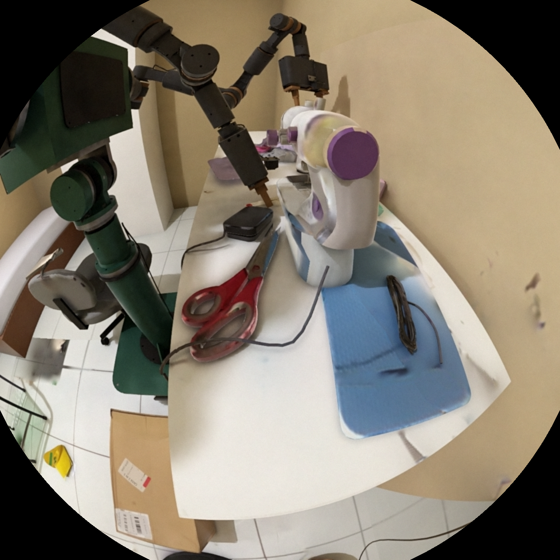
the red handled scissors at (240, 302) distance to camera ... 232 mm
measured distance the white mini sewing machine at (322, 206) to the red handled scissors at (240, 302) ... 135 mm
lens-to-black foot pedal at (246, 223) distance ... 319 mm
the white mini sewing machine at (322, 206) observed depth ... 205 mm
